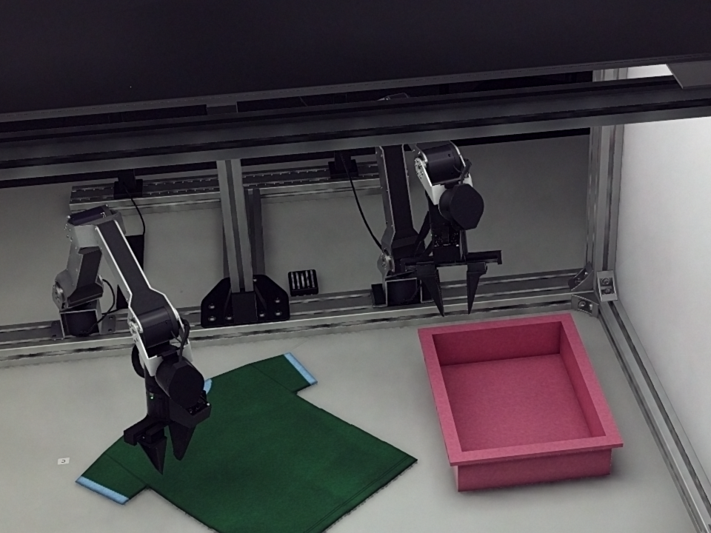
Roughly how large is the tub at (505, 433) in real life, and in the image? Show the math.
Real size ≈ 27.6 cm
Edges: (437, 410), (601, 391)
Size in pixels = √((601 − 437)² + (410 − 391)²) = 165 px
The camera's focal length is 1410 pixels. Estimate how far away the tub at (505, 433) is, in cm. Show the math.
Depth = focal length × real size / size in pixels = 1410 × 27.6 / 165 = 235.9 cm
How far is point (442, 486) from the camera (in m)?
2.262
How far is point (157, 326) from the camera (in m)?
2.106
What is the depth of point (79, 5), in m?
1.835
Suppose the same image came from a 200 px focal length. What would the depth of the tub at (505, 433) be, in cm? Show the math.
Depth = focal length × real size / size in pixels = 200 × 27.6 / 165 = 33.5 cm
